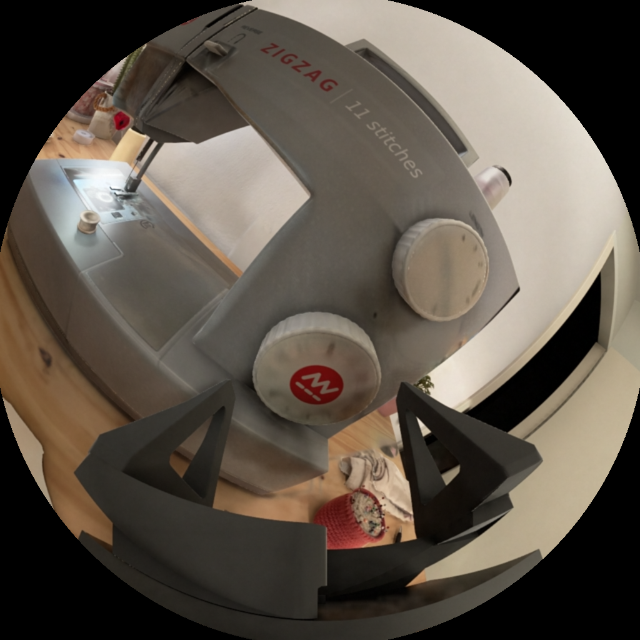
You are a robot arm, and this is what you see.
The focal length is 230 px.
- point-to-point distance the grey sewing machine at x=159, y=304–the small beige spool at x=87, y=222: 0.086 m
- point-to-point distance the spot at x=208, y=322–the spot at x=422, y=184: 0.146 m
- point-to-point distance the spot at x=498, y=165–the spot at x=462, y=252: 0.197 m
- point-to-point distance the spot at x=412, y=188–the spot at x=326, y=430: 0.177 m
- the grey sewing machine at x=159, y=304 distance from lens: 0.123 m
